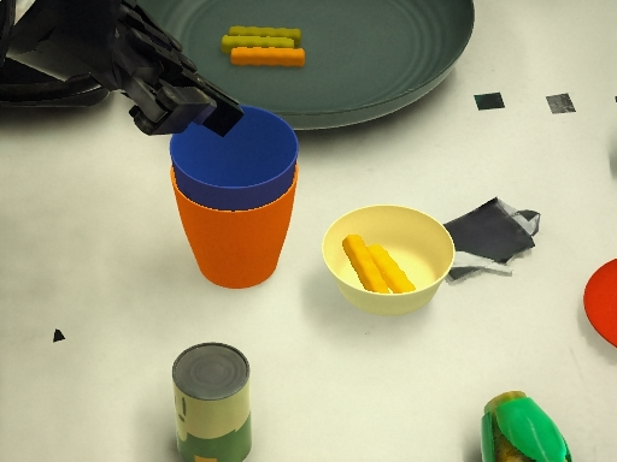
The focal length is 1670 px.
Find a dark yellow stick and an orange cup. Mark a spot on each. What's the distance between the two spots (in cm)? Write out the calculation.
Dark yellow stick: pixel (244, 30), depth ~ 123.1 cm
Orange cup: pixel (225, 240), depth ~ 101.2 cm
Difference in the image plane ~ 15.4 cm
Depth difference = 123.1 - 101.2 = 21.9 cm
Straight-line distance = sqrt(difference in the image plane**2 + depth difference**2) = sqrt(15.4**2 + 21.9**2) = 26.8 cm
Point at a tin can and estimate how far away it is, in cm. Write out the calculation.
Location: (212, 438)
Opposite edges: (174, 403), (250, 401)
Apparent size = sqrt((250 - 174)**2 + (403 - 401)**2) = 76 px
Real size ~ 4.2 cm
Depth = focal length * real size / apparent size = 1670 * 4.2 / 76 = 92.3 cm
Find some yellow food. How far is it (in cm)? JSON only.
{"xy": [375, 285], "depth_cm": 102.8}
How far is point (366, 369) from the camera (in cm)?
100.5
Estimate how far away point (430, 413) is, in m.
0.98
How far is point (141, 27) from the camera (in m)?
0.98
